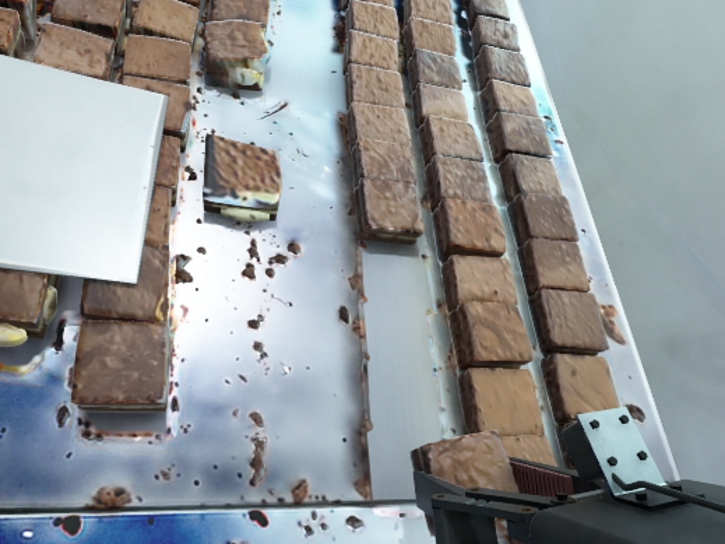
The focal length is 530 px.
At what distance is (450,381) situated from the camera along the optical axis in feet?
1.511

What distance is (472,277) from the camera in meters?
0.492

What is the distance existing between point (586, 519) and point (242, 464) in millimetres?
242

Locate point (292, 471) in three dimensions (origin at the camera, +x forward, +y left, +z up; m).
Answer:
(0.379, 0.051, -0.146)

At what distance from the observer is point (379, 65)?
60.0 centimetres

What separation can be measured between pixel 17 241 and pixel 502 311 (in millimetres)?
388

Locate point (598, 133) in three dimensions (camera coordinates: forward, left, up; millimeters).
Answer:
(1496, -641, 376)

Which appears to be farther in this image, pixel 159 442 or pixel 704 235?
pixel 704 235

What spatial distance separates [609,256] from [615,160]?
25.3 centimetres

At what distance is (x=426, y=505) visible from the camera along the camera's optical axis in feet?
1.070

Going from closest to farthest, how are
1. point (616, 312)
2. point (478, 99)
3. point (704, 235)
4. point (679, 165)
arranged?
1. point (616, 312)
2. point (478, 99)
3. point (704, 235)
4. point (679, 165)

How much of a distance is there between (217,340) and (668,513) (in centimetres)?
30.9

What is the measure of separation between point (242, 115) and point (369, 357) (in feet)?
0.903

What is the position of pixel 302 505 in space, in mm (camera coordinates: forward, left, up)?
(377, 44, -170)

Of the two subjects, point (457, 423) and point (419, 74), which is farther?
point (419, 74)

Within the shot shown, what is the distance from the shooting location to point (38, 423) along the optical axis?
0.338 metres

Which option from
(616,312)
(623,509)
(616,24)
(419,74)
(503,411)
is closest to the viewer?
(623,509)

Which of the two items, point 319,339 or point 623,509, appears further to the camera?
point 319,339

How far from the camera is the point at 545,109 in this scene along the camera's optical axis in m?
0.705

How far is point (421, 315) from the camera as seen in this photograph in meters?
0.484

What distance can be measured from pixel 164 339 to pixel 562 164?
515 millimetres

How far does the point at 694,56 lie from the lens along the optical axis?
124.3 cm

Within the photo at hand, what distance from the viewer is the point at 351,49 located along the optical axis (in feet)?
1.967
